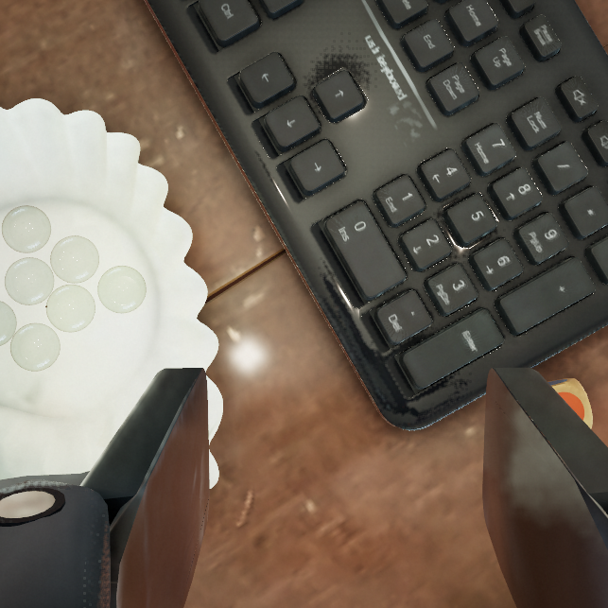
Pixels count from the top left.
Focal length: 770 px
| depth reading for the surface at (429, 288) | 11.1in |
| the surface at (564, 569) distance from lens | 2.7in |
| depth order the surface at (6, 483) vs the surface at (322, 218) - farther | the surface at (322, 218) |
